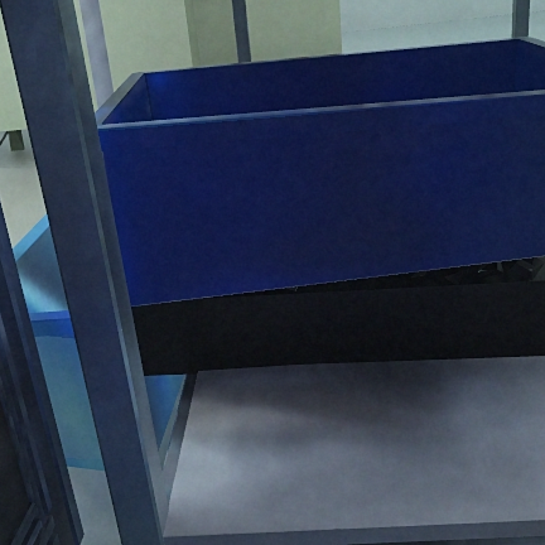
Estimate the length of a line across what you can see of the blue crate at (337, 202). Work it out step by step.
True size ≈ 31.9 cm
Edges: (384, 49), (400, 360)
Apparent size = √((400 − 384)² + (360 − 49)²) = 311 px
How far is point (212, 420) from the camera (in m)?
0.633
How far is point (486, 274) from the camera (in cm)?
64.1
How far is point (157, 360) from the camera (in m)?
0.716
